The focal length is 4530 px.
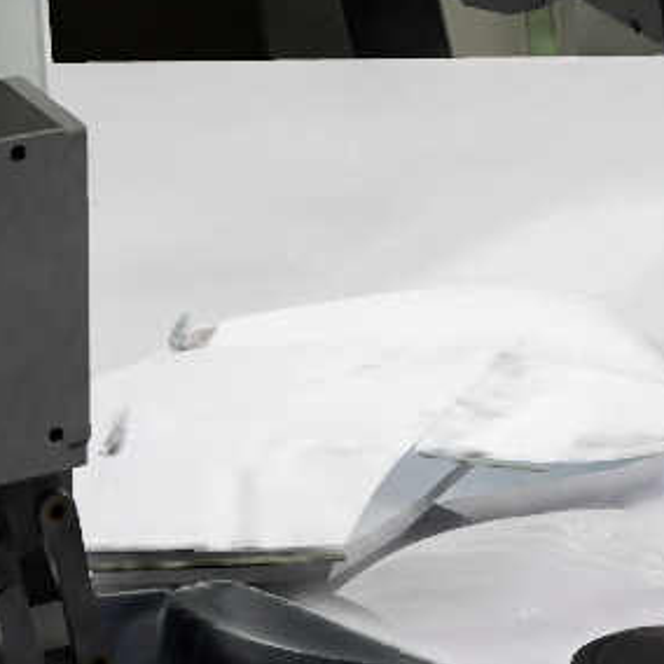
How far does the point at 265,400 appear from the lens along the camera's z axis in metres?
1.556

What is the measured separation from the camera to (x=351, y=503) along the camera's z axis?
1493 millimetres

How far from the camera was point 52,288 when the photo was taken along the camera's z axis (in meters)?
1.128

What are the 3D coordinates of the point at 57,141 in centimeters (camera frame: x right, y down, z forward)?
(-6.7, -4.7, 111.2)

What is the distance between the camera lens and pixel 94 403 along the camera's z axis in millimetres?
1586

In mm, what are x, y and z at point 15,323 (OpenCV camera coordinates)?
(-79, -2, 1126)

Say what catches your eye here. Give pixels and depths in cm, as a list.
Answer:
- clear plastic bag [450, 585]: 146.6 cm
- white package [272, 457]: 151.3 cm

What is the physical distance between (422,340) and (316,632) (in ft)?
0.677

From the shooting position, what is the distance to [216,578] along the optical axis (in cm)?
150.9

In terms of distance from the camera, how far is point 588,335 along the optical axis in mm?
1635

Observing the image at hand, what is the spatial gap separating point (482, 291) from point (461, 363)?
108 mm

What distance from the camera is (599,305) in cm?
167.2

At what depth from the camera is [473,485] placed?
5.069ft
